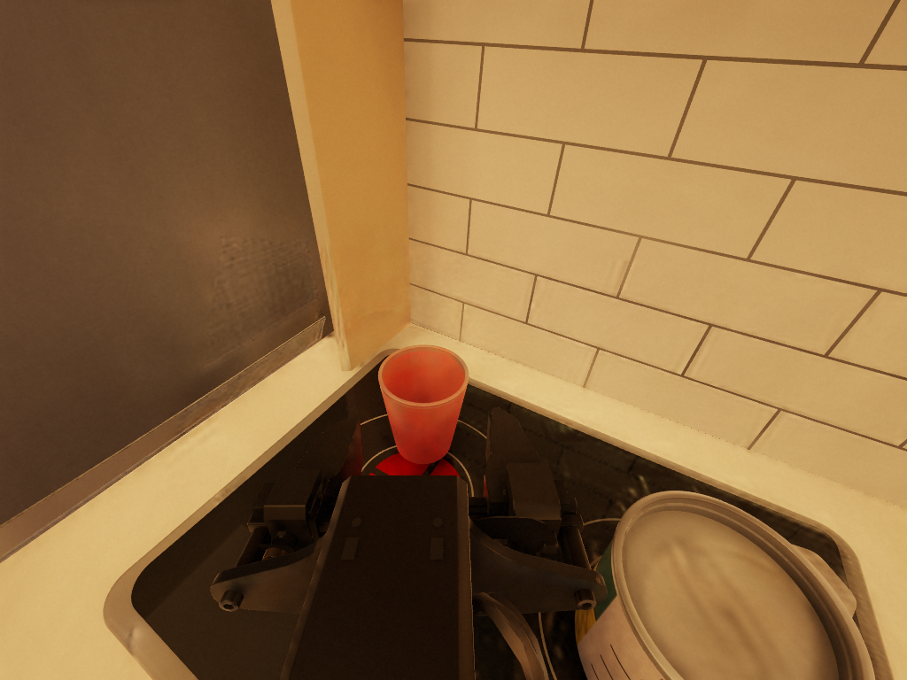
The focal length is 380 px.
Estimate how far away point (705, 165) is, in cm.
16.9
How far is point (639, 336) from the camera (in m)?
0.23
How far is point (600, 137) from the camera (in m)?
0.18
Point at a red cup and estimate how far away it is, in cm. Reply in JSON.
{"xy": [418, 423], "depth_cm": 17.5}
